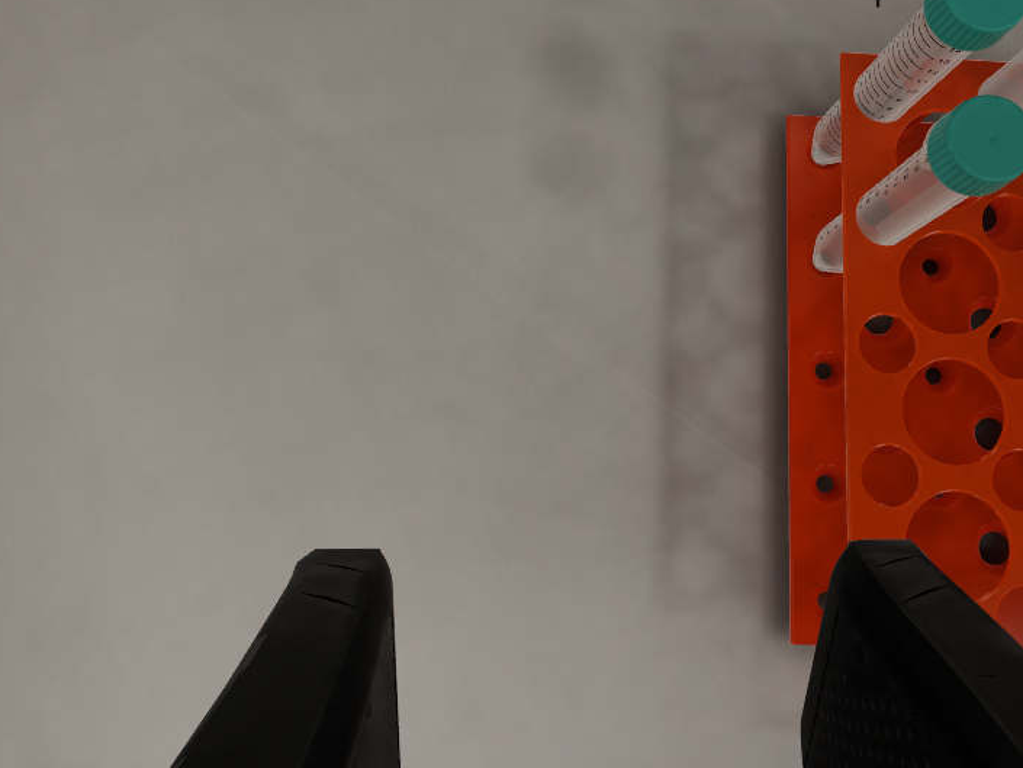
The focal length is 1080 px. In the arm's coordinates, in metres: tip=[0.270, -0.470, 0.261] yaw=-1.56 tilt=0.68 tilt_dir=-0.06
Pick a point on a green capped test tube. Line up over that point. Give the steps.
Green capped test tube: pixel (898, 63)
Where the gripper would land: (481, 555)
Gap right in the image: about 0.105 m
Gap up in the image: about 0.128 m
Image right, in the arm's axes = (cos(yaw), sin(yaw)) = (cos(-1.56), sin(-1.56)) = (0.011, -1.000)
Image up, in the arm's axes = (-sin(yaw), cos(yaw)) = (1.000, 0.011)
Move = gap right * image right + gap up * image up = 0.105 * (0.011, -1.000) + 0.128 * (1.000, 0.011) = (0.129, -0.104) m
Goal = tip + move = (0.270, -0.470) + (0.129, -0.104) = (0.399, -0.574) m
Length of the move = sqrt(0.129^2 + (-0.104)^2) = 0.166 m
Lined up before moving (within 0.02 m)? 0.166 >= 0.02, so no
